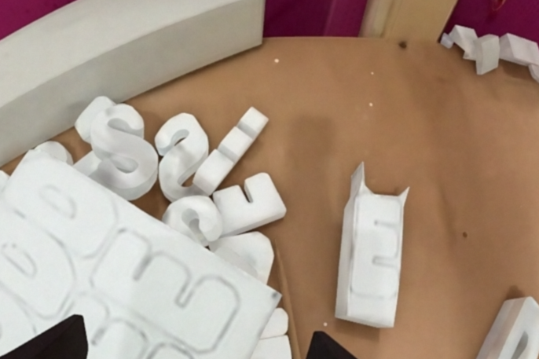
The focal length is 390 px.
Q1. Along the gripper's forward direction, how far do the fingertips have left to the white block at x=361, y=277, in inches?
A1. 3.9 in

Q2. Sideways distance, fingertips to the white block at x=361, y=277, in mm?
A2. Right 89 mm

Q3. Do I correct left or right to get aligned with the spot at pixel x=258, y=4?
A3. Right

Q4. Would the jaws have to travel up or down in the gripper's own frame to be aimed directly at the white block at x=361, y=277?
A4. Down

